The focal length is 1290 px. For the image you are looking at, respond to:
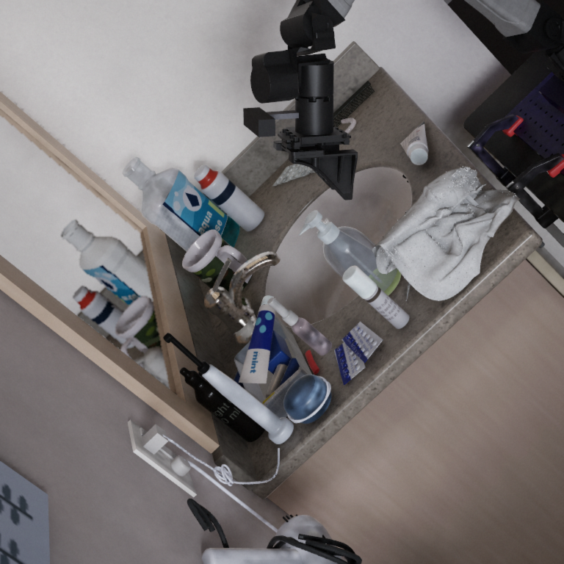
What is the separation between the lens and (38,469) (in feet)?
4.80

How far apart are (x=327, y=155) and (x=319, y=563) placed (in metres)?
0.59

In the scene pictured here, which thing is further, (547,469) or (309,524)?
(547,469)

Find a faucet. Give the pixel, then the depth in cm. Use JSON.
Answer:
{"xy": [243, 322], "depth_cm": 231.0}

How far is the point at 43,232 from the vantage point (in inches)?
82.98

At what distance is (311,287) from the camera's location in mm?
2488

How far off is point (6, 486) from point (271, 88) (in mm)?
738

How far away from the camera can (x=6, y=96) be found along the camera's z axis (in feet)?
8.40

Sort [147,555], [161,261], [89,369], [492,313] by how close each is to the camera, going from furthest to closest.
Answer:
1. [161,261]
2. [492,313]
3. [89,369]
4. [147,555]

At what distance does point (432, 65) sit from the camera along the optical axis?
269.3cm

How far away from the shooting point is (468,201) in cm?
196.5

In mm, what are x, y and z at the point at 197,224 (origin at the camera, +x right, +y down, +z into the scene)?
(-166, -114, 2559)

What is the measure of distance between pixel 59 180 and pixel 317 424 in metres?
0.78

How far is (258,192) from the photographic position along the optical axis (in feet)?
8.88

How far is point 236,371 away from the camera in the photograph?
7.389 ft

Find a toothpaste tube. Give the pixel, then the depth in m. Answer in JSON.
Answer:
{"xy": [264, 335], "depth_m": 2.135}

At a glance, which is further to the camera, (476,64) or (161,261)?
(476,64)

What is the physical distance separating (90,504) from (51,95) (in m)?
1.27

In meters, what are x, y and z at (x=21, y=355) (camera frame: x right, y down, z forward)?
(-0.336, 0.095, 1.670)

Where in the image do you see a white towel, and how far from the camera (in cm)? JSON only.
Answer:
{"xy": [468, 216], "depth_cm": 192.9}

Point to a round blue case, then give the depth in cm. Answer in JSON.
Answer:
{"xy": [310, 408], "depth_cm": 194.0}

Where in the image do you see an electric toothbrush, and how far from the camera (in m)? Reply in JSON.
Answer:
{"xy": [284, 429], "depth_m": 1.979}
